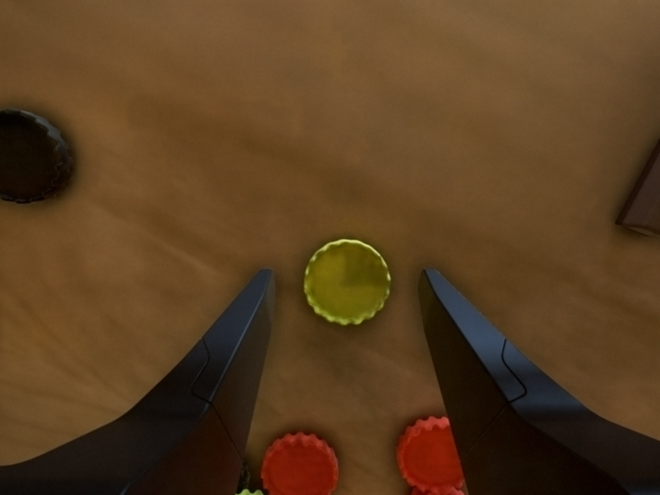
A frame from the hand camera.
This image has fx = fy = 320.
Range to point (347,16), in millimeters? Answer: 107 millimeters
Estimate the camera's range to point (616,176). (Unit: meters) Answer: 0.12 meters
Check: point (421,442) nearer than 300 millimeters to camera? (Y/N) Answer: Y
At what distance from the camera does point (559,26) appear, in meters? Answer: 0.11 meters
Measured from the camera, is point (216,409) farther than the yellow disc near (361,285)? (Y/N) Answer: N
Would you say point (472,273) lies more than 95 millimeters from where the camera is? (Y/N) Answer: Y
